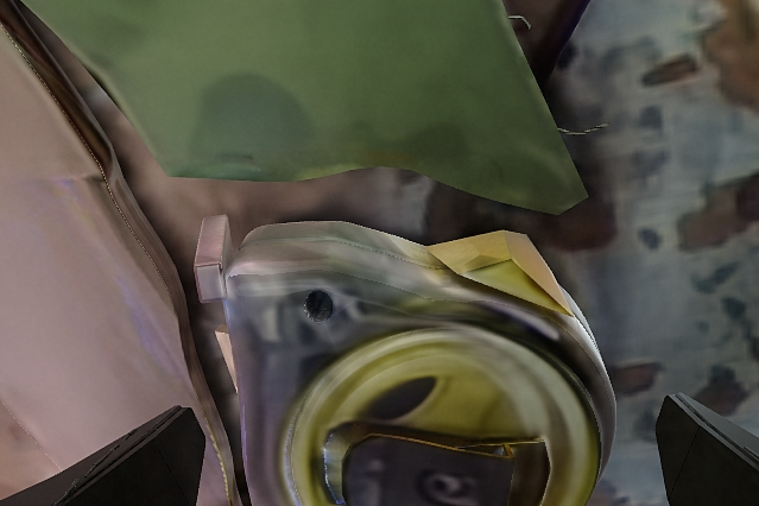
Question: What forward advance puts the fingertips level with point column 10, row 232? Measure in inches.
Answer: About 1.0 inches along the axis.

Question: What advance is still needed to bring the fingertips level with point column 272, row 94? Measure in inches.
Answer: Approx. 1.5 inches.

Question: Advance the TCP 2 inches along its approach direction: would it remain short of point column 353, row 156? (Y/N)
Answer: N

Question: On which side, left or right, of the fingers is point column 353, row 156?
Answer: Left, judging by the image.

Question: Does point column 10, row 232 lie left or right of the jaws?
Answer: Going by the photo, left.

